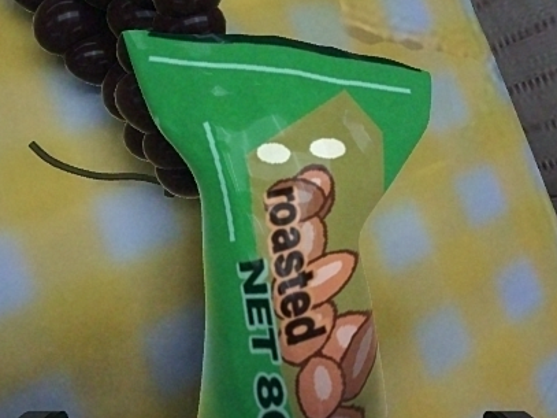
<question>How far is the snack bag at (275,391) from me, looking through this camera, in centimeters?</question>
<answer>10.1cm</answer>
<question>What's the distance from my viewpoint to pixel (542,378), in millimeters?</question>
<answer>212mm</answer>
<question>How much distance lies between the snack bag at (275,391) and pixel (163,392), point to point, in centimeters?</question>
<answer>6.9cm</answer>
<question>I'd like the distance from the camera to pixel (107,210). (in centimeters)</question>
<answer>14.4cm</answer>
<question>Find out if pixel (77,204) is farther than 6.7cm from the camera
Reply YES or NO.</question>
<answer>YES</answer>
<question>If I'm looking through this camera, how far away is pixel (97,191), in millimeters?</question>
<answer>143mm</answer>
